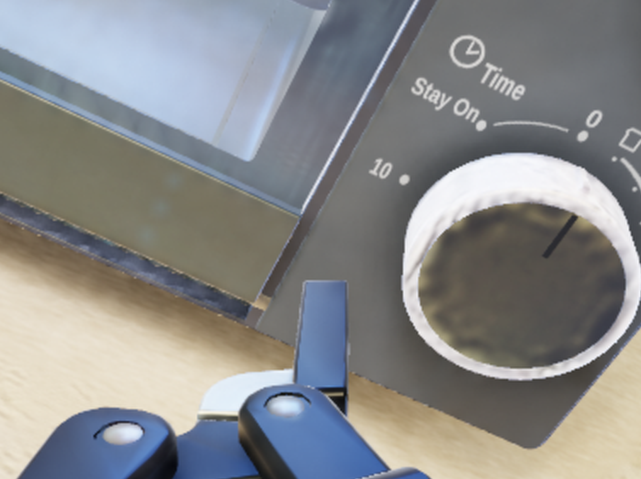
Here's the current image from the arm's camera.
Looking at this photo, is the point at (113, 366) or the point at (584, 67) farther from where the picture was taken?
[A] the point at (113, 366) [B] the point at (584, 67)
[A] the point at (113, 366)
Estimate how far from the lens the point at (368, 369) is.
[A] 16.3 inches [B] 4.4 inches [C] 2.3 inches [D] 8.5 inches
[D] 8.5 inches
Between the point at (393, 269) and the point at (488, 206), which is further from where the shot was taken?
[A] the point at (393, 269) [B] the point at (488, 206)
[A] the point at (393, 269)
